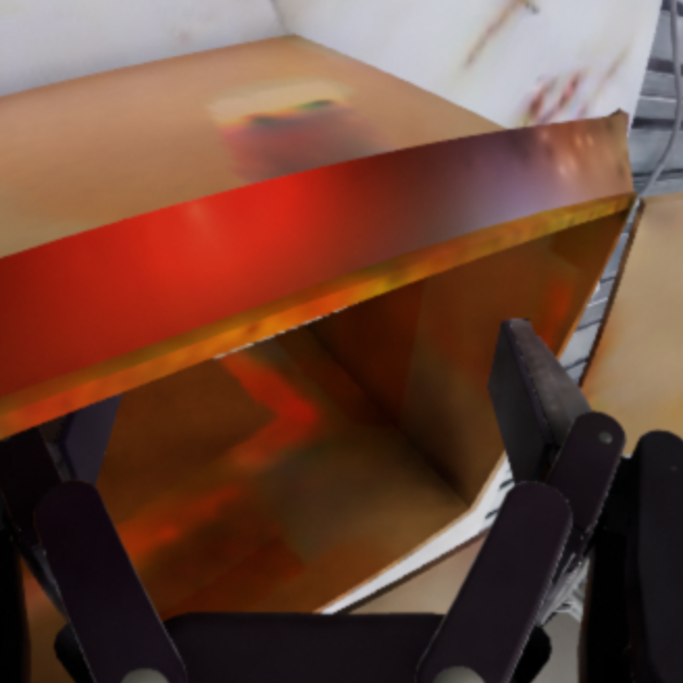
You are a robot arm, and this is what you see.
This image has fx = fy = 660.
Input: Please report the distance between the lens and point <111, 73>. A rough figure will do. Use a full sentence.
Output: Measured from the camera, point <111, 73> is 18 cm away.
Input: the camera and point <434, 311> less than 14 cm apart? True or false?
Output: False.
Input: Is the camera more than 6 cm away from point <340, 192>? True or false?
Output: True.
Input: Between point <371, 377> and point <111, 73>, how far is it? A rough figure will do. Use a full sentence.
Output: The real-world distance between point <111, 73> and point <371, 377> is approximately 13 cm.
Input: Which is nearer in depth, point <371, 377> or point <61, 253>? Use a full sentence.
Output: Between point <371, 377> and point <61, 253>, the one more in the foreground is point <61, 253>.
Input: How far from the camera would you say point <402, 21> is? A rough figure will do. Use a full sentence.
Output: From the viewpoint of this photo, point <402, 21> is 23 cm away.
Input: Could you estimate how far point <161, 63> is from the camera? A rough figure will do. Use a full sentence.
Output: In camera coordinates, point <161, 63> has a depth of 18 cm.
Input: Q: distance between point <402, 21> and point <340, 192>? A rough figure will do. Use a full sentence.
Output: Point <402, 21> and point <340, 192> are 18 cm apart.
